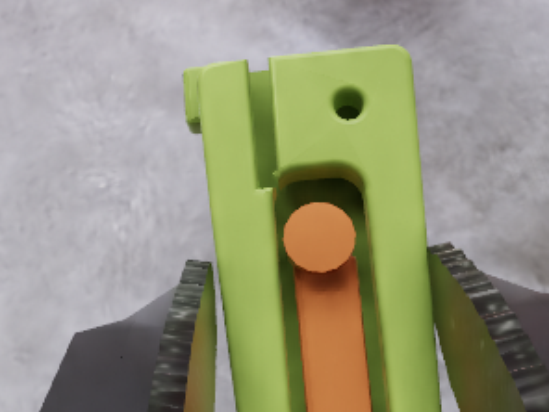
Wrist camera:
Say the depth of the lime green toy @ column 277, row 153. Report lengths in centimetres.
13.3
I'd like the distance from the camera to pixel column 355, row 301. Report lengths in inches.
5.1
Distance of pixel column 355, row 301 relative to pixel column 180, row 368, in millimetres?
46
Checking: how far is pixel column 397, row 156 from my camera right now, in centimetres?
13.2
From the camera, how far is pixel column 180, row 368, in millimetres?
88
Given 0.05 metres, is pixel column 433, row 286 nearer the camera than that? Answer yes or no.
no
